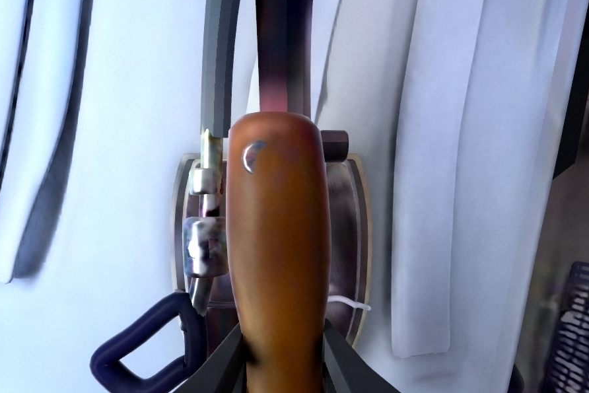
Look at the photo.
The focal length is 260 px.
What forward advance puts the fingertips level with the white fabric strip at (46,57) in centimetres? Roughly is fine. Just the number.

13

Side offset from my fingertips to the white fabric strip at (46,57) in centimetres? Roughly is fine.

left by 16

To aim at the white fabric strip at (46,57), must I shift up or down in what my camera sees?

up

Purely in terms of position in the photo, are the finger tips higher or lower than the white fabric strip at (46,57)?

lower

